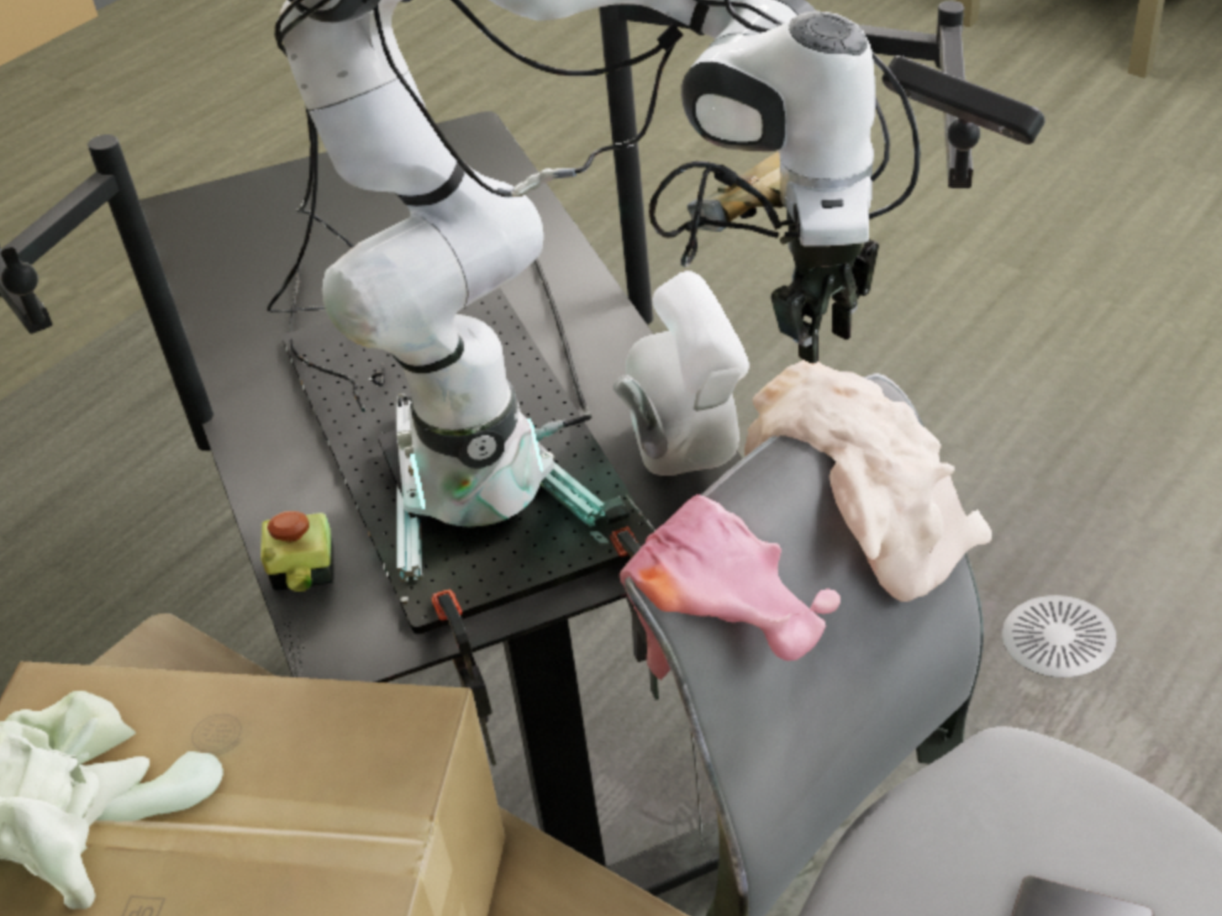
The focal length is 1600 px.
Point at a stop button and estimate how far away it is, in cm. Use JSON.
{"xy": [286, 553], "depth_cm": 184.3}
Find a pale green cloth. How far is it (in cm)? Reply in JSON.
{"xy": [4, 773], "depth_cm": 139.7}
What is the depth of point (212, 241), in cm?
239.5
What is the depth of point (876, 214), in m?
1.512
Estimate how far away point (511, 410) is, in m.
1.838
